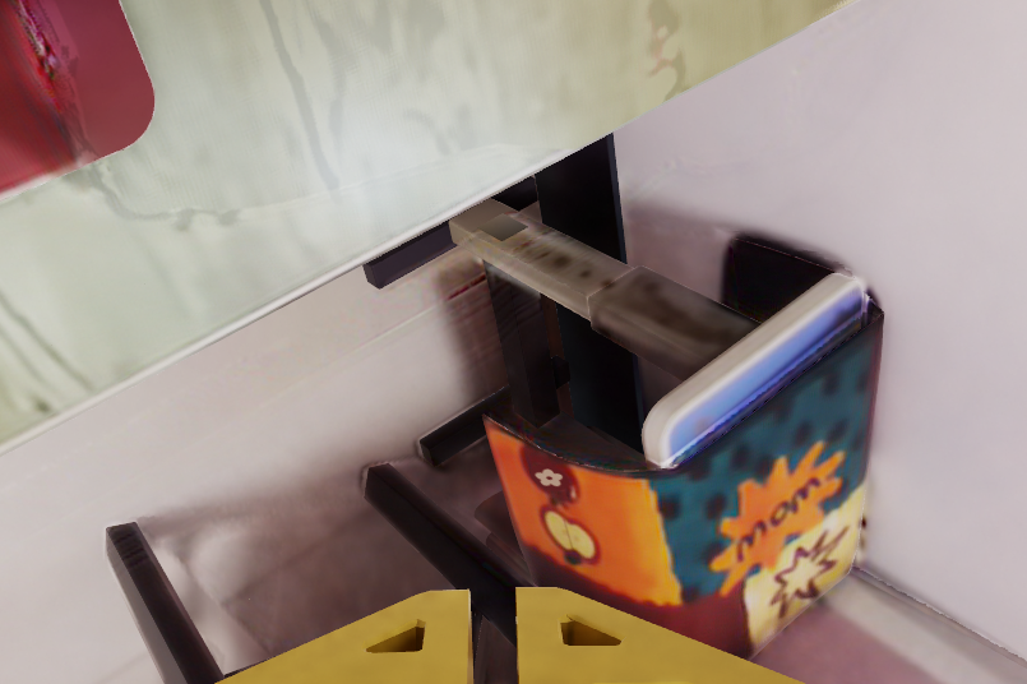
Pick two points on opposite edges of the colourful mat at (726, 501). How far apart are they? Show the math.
Actual size: about 32.8 cm
Edges: (528, 565), (871, 456)
Apparent size = sqrt((871 - 528)^2 + (565 - 456)^2) = 360 px
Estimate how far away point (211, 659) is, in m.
0.770
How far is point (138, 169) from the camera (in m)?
0.319
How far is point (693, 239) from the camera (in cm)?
91.6
